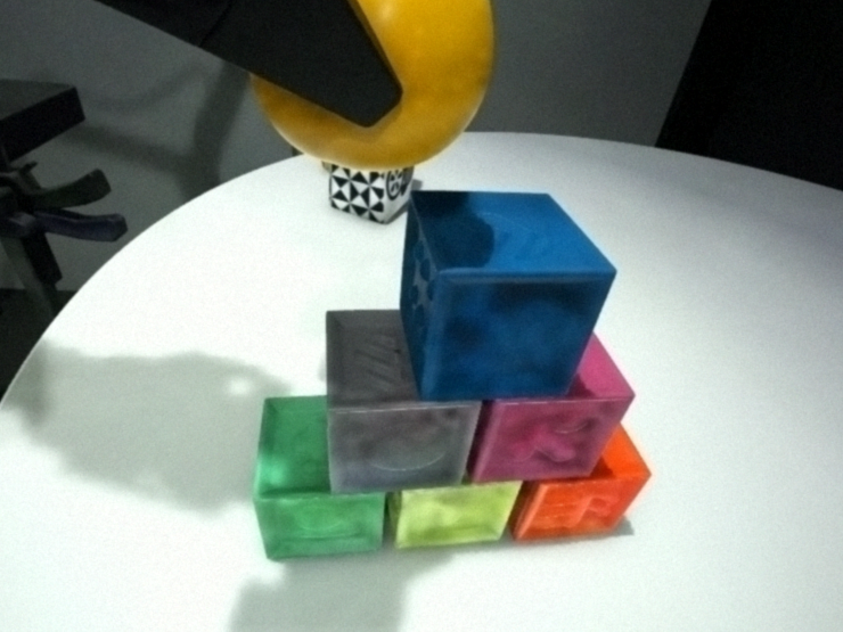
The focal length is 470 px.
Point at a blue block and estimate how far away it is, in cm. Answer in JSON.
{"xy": [539, 293], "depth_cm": 14.0}
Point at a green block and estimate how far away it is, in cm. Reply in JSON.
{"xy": [286, 490], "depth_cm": 19.1}
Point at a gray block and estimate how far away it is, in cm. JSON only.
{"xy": [374, 427], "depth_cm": 17.0}
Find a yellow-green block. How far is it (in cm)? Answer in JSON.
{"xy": [484, 517], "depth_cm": 22.3}
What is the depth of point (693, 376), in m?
0.334
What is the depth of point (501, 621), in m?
0.204
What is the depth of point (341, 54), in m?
0.089
